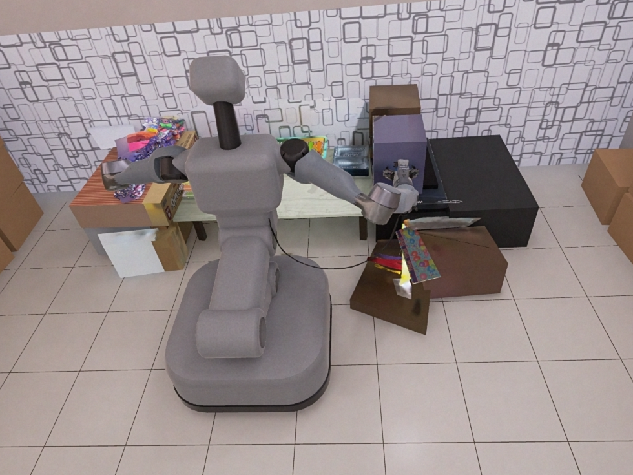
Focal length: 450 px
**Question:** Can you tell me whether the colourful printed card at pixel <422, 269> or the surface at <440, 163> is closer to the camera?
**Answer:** The colourful printed card at pixel <422, 269>

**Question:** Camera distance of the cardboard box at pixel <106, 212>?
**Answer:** ~2.09 meters

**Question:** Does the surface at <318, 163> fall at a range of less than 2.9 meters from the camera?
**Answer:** Yes

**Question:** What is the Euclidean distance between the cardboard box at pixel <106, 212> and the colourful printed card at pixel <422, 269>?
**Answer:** ~1.45 meters

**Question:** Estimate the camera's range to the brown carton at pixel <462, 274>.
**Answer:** ~1.84 meters

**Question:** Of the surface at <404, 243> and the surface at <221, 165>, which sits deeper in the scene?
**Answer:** The surface at <404, 243>

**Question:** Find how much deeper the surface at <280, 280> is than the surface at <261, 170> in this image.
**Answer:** ~0.30 meters

